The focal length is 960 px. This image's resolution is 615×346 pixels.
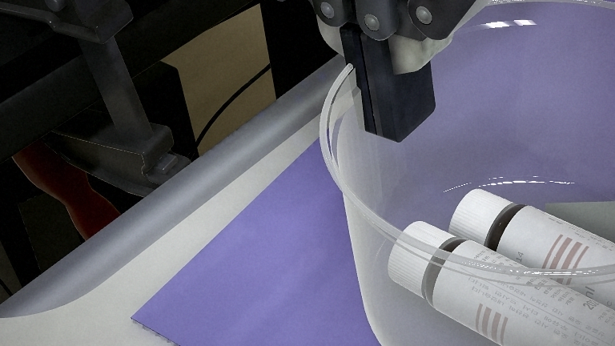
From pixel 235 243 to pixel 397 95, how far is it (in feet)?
0.290

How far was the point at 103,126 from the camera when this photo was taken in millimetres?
446

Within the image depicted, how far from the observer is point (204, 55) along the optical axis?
1.737 meters

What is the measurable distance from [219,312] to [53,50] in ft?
0.489

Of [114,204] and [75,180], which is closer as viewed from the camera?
[75,180]

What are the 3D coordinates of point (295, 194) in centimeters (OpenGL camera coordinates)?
(-0.5, -0.8, -34.9)

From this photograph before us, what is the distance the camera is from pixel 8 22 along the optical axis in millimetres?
404

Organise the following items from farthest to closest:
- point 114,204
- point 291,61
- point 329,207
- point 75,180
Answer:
1. point 114,204
2. point 291,61
3. point 75,180
4. point 329,207

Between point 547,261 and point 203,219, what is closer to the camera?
point 547,261

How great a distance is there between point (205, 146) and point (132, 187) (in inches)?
42.89

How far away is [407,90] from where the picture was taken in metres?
0.283

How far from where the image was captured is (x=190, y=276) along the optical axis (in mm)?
324

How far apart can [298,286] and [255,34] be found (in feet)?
4.874

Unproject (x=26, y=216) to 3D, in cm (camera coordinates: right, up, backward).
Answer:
(-23.6, -3.7, -80.1)

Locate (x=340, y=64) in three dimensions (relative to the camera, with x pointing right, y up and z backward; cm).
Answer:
(1.5, 4.8, -42.3)

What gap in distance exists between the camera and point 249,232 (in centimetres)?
33.7

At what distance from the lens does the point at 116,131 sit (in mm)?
440

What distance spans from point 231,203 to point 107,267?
51mm

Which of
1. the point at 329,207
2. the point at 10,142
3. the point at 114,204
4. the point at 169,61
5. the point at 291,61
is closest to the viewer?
the point at 329,207

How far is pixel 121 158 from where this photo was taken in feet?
1.462

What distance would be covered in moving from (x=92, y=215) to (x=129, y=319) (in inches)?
7.96

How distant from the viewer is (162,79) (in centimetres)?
89.3

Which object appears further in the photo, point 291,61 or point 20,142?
point 291,61
